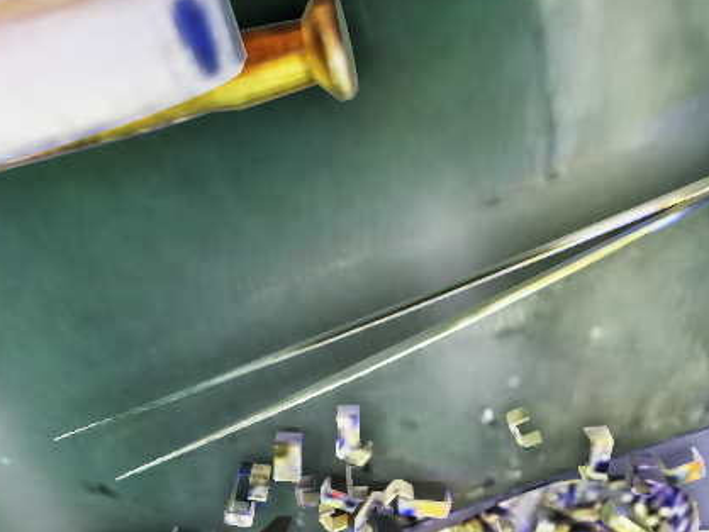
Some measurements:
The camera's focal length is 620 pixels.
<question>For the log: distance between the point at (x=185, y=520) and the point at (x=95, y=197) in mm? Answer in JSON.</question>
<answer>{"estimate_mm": 91}</answer>
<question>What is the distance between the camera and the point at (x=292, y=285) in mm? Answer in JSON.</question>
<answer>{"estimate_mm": 132}</answer>
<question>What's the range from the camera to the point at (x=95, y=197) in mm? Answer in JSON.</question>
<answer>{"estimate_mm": 124}</answer>
